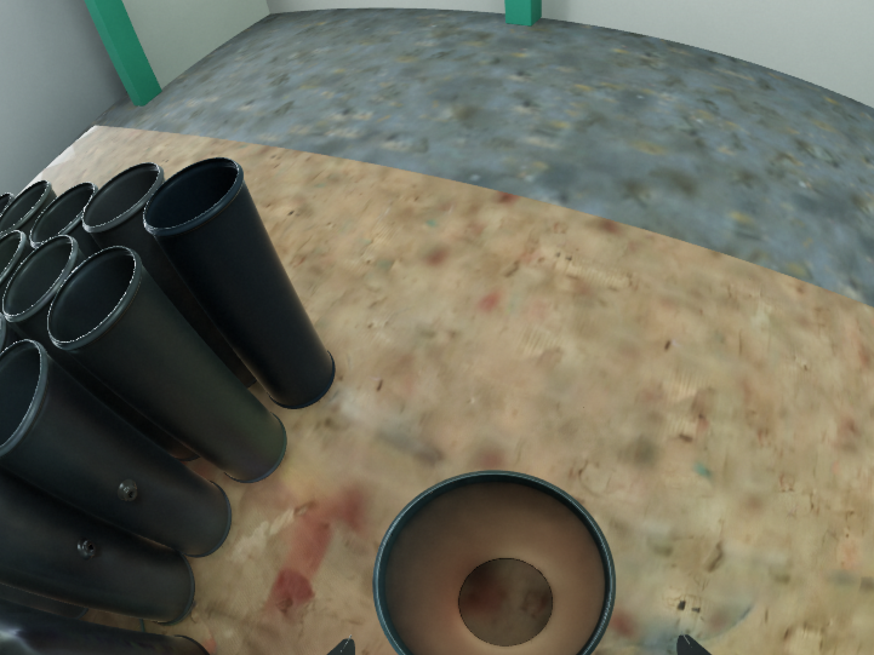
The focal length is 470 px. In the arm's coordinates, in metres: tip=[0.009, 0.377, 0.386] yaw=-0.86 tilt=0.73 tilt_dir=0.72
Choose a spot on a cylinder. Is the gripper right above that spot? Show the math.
Cylinder: pixel (584, 578)
Where the gripper would land: (508, 626)
Offset right in the picture ≈ 0.036 m
Offset up in the picture ≈ 0.026 m
Picture right, in the arm's axes = (cos(yaw), sin(yaw)) = (cos(-0.86), sin(-0.86)) = (0.652, -0.758)
Picture up, in the arm's axes = (-sin(yaw), cos(yaw)) = (0.758, 0.652)
Move = offset right * picture right + offset up * picture up = 0.036 * (0.652, -0.758) + 0.026 * (0.758, 0.652) = (0.043, -0.010) m
Goal = tip + move = (0.009, 0.377) + (0.043, -0.010) = (0.052, 0.367) m
Distance to move = sqrt(0.043^2 + (-0.010)^2) = 0.044 m
Lined up (within 0.02 m)? 0.044 >= 0.02, so no
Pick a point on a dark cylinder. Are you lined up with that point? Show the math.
Dark cylinder: pixel (178, 367)
Where the gripper would land: (508, 626)
Offset right in the picture ≈ -0.241 m
Offset up in the picture ≈ 0.148 m
Picture right, in the arm's axes = (cos(yaw), sin(yaw)) = (cos(-0.86), sin(-0.86)) = (0.652, -0.758)
Picture up, in the arm's axes = (-sin(yaw), cos(yaw)) = (0.758, 0.652)
Move = offset right * picture right + offset up * picture up = -0.241 * (0.652, -0.758) + 0.148 * (0.758, 0.652) = (-0.045, 0.279) m
Goal = tip + move = (0.009, 0.377) + (-0.045, 0.279) = (-0.036, 0.656) m
Distance to move = sqrt((-0.045)^2 + 0.279^2) = 0.283 m
Lined up (within 0.02 m)? 0.283 >= 0.02, so no
